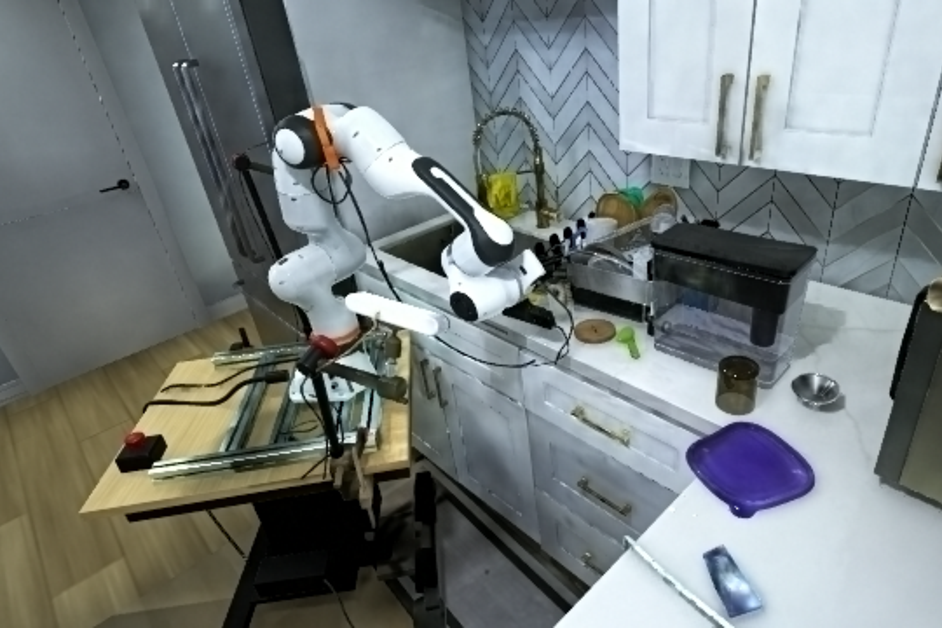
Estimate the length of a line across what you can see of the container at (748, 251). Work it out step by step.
True span ≈ 27.9 cm
Edges: (659, 235), (807, 263)
Span in pixels = √((807 − 659)² + (263 − 235)²) = 151 px
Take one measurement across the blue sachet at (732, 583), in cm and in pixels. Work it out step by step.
True span ≈ 10.0 cm
Edges: (714, 547), (748, 614)
Span in pixels = √((748 − 714)² + (614 − 547)²) = 75 px
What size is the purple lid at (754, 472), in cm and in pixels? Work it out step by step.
True span ≈ 16.6 cm
Edges: (715, 432), (784, 502)
Span in pixels = √((784 − 715)² + (502 − 432)²) = 98 px
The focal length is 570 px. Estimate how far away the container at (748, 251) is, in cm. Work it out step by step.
Depth = focal length × true span ÷ span in pixels = 570 × 27.9 ÷ 151 = 105.3 cm
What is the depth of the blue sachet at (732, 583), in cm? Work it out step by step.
Depth = focal length × true span ÷ span in pixels = 570 × 10.0 ÷ 75 = 76.0 cm
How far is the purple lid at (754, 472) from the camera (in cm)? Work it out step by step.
Depth = focal length × true span ÷ span in pixels = 570 × 16.6 ÷ 98 = 96.6 cm
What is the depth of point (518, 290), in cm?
120.0
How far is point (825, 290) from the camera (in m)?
1.413
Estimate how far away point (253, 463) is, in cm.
130.6
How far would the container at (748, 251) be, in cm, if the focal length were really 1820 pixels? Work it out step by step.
Depth = focal length × true span ÷ span in pixels = 1820 × 27.9 ÷ 151 = 336.3 cm
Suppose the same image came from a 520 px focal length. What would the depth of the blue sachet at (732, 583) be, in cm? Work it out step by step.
Depth = focal length × true span ÷ span in pixels = 520 × 10.0 ÷ 75 = 69.3 cm
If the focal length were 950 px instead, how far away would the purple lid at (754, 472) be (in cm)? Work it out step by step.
Depth = focal length × true span ÷ span in pixels = 950 × 16.6 ÷ 98 = 160.9 cm
